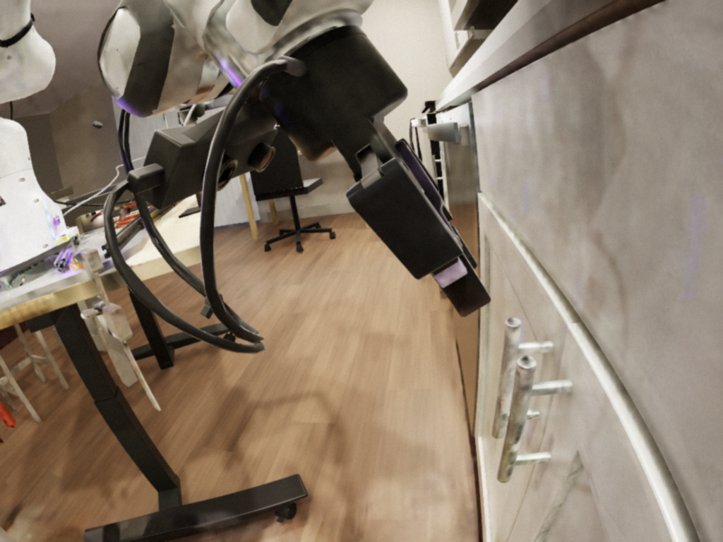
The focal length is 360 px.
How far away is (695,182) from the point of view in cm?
7.7

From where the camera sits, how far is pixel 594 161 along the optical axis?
0.153m

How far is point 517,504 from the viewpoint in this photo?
1.022 feet

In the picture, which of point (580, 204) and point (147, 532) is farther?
point (147, 532)

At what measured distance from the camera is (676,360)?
0.093m

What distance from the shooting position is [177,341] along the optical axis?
148.4 cm

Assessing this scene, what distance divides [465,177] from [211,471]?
1069 millimetres

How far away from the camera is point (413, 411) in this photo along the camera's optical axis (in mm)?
1071

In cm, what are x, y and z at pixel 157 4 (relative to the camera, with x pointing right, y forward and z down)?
(-12.5, 15.1, -16.3)

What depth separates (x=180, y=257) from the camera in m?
0.444

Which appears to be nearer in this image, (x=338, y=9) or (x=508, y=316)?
(x=338, y=9)

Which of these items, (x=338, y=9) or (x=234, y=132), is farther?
(x=234, y=132)

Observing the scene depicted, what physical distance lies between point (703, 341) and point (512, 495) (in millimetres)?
364

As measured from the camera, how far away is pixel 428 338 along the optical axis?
56.80 inches

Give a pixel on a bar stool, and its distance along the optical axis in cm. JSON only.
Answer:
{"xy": [16, 388], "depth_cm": 100.5}

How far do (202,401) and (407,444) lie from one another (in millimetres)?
796

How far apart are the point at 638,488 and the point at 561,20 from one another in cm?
22.1

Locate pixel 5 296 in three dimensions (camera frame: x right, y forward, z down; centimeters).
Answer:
(-54.1, 35.1, 3.9)
